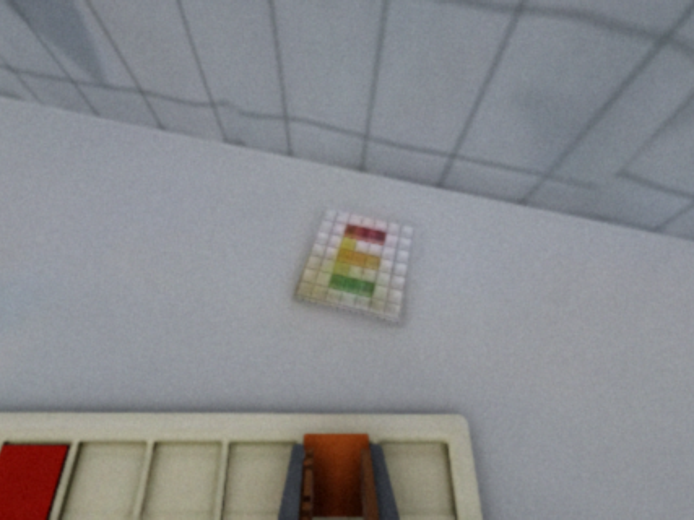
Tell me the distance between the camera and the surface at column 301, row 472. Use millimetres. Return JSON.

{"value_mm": 103}

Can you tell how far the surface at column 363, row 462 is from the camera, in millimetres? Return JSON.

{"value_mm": 108}

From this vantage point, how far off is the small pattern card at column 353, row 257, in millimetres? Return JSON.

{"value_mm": 166}

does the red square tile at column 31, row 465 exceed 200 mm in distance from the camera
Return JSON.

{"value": false}

